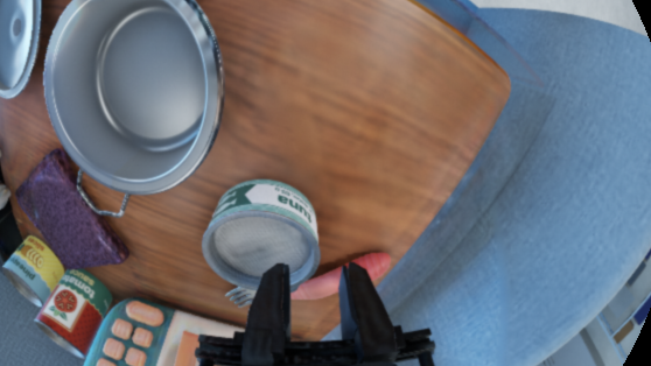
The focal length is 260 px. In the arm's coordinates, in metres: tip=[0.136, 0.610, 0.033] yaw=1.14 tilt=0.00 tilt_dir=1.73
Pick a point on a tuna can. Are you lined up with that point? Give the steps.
Tuna can: at (265, 211)
Spot straight below the gripper: (314, 259)
Offset right in the image ~ -0.024 m
Offset up in the image ~ 0.033 m
Image right, in the arm's axes = (cos(yaw), sin(yaw)) = (cos(1.14), sin(1.14)) = (0.418, 0.909)
Image up, in the arm's axes = (-sin(yaw), cos(yaw)) = (-0.909, 0.418)
Move = offset right * image right + offset up * image up = -0.024 * (0.418, 0.909) + 0.033 * (-0.909, 0.418) = (-0.040, -0.008) m
New position = tip + move = (0.136, 0.610) + (-0.040, -0.008) = (0.096, 0.602) m
Length of the move = sqrt((-0.040)**2 + (-0.008)**2) = 0.041 m
Lined up (within 0.02 m)? 0.041 >= 0.02, so no
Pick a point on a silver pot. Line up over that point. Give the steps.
Silver pot: at (134, 133)
Spot straight below the gripper: (314, 259)
Offset right in the image ~ -0.104 m
Offset up in the image ~ 0.064 m
Image right, in the arm's axes = (cos(yaw), sin(yaw)) = (cos(1.14), sin(1.14)) = (0.418, 0.909)
Image up, in the arm's axes = (-sin(yaw), cos(yaw)) = (-0.909, 0.418)
Move = offset right * image right + offset up * image up = -0.104 * (0.418, 0.909) + 0.064 * (-0.909, 0.418) = (-0.102, -0.068) m
New position = tip + move = (0.136, 0.610) + (-0.102, -0.068) = (0.034, 0.542) m
Length of the move = sqrt((-0.102)**2 + (-0.068)**2) = 0.123 m
Lined up to begin with (within 0.02 m)? 0.123 >= 0.02, so no
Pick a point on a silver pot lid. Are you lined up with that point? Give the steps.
Silver pot lid: at (19, 86)
Spot straight below the gripper: (314, 259)
Offset right in the image ~ -0.189 m
Offset up in the image ~ 0.112 m
Image right, in the arm's axes = (cos(yaw), sin(yaw)) = (cos(1.14), sin(1.14)) = (0.418, 0.909)
Image up, in the arm's axes = (-sin(yaw), cos(yaw)) = (-0.909, 0.418)
Move = offset right * image right + offset up * image up = -0.189 * (0.418, 0.909) + 0.112 * (-0.909, 0.418) = (-0.181, -0.125) m
New position = tip + move = (0.136, 0.610) + (-0.181, -0.125) = (-0.045, 0.485) m
Length of the move = sqrt((-0.181)**2 + (-0.125)**2) = 0.220 m
Lined up (within 0.02 m)? 0.220 >= 0.02, so no
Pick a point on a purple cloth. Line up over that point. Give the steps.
Purple cloth: at (91, 231)
Spot straight below the gripper: (314, 259)
Offset right in the image ~ -0.174 m
Offset up in the image ~ -0.011 m (measured parallel to the ground, though from here the point appears above the landing spot)
Image right, in the arm's axes = (cos(yaw), sin(yaw)) = (cos(1.14), sin(1.14)) = (0.418, 0.909)
Image up, in the arm's axes = (-sin(yaw), cos(yaw)) = (-0.909, 0.418)
Move = offset right * image right + offset up * image up = -0.174 * (0.418, 0.909) + (-0.011) * (-0.909, 0.418) = (-0.063, -0.163) m
New position = tip + move = (0.136, 0.610) + (-0.063, -0.163) = (0.073, 0.447) m
Length of the move = sqrt((-0.063)**2 + (-0.163)**2) = 0.175 m
Lined up to begin with (within 0.02 m)? 0.175 >= 0.02, so no
